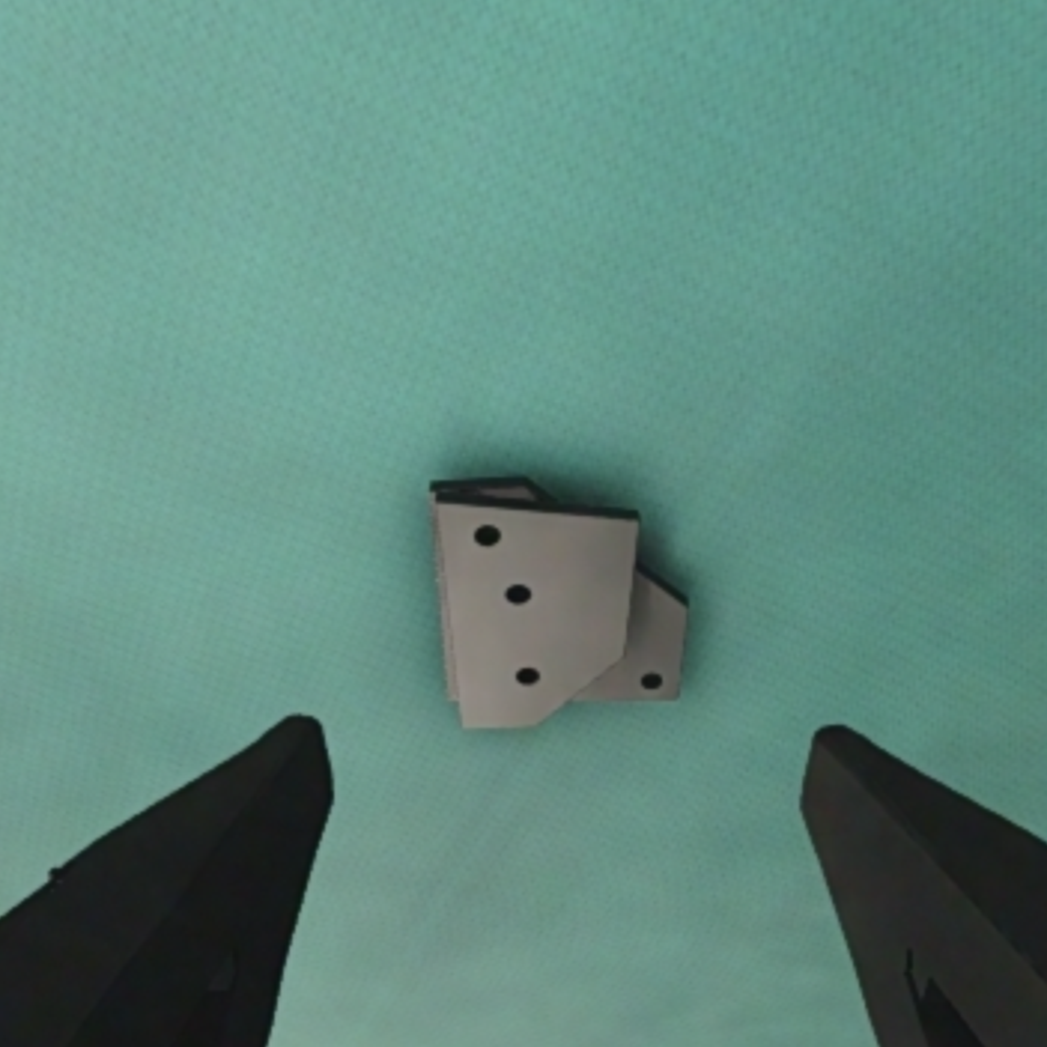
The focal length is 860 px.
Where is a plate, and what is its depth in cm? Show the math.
Pixel: (562, 607)
Edge pixels: (448, 610), (628, 610)
Apparent size = 628 − 448 = 180 px
Actual size ≈ 3.7 cm
Distance from the camera = focal length × actual size / apparent size = 860 × 3.7 / 180 = 17.7 cm
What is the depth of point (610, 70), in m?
0.129
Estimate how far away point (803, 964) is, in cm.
27.6
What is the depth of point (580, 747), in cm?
21.7
